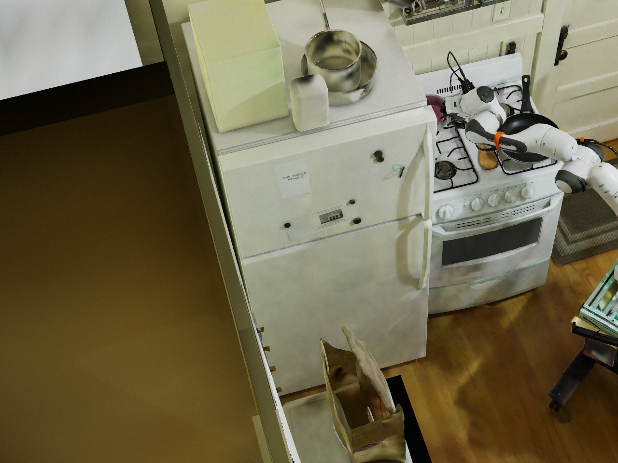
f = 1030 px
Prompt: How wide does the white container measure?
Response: about 0.4 feet

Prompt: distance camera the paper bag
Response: about 11.8 feet

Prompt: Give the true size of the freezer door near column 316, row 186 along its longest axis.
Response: about 2.4 feet

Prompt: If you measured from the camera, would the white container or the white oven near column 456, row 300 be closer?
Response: the white container

